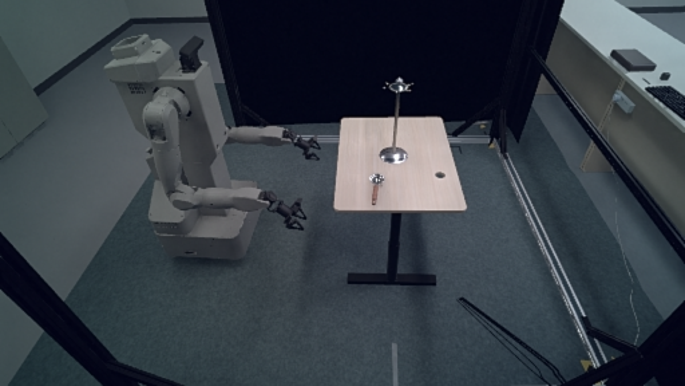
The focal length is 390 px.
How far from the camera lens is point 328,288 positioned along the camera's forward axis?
85.92 inches

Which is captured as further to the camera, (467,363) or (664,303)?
(664,303)

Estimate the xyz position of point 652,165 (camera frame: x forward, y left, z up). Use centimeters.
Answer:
(217.1, -173.4, 15.4)

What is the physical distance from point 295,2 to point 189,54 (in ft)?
4.614

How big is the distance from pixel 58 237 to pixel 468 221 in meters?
2.702

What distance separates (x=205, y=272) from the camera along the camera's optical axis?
2.297 m

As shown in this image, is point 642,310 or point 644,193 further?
point 642,310

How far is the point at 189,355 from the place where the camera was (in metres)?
1.919

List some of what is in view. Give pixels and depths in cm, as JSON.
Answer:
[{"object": "steel utensil stand", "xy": [392, 153], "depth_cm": 203.0}]

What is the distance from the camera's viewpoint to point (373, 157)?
6.699 feet

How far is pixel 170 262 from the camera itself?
2.368 meters

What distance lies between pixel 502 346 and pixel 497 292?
0.311m

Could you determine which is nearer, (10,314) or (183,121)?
(183,121)

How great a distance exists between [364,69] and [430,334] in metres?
2.036

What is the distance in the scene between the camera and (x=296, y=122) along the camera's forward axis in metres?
3.422

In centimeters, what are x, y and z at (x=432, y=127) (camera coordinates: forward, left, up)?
(223.3, -52.0, 37.4)

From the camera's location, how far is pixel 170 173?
5.904ft

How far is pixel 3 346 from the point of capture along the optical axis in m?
1.997
